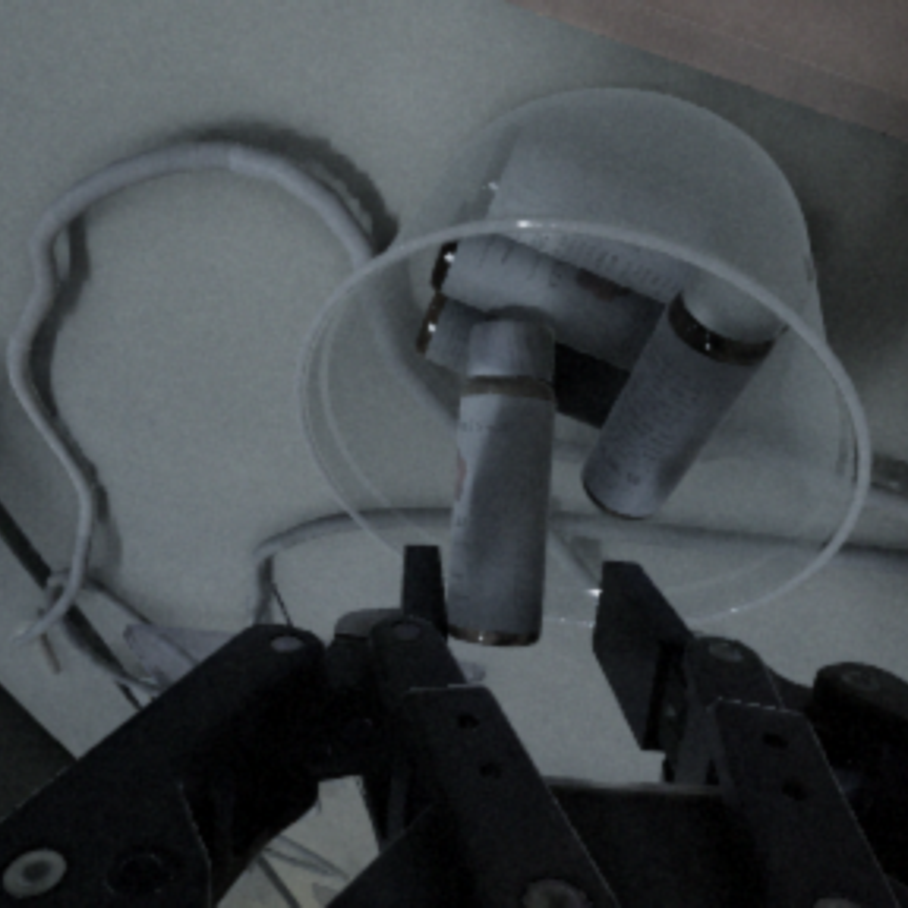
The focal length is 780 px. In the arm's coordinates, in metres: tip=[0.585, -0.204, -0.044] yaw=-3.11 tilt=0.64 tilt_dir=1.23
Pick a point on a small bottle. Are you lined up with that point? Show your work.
Small bottle: pixel (490, 565)
Going straight down, the gripper lands at: (536, 511)
Offset right in the image ≈ -0.007 m
Offset up in the image ≈ -0.007 m
Image right, in the arm's axes = (cos(yaw), sin(yaw)) = (cos(-3.11), sin(-3.11)) = (-1.000, -0.032)
Image up, in the arm's axes = (-sin(yaw), cos(yaw)) = (0.032, -1.000)
Move = offset right * image right + offset up * image up = -0.007 * (-1.000, -0.032) + (-0.007) * (0.032, -1.000) = (0.007, 0.007) m
Goal = tip + move = (0.585, -0.204) + (0.007, 0.007) = (0.592, -0.197) m
Length of the move = sqrt(0.007^2 + 0.007^2) = 0.010 m
Lined up (within 0.02 m)? 0.010 < 0.02, so yes
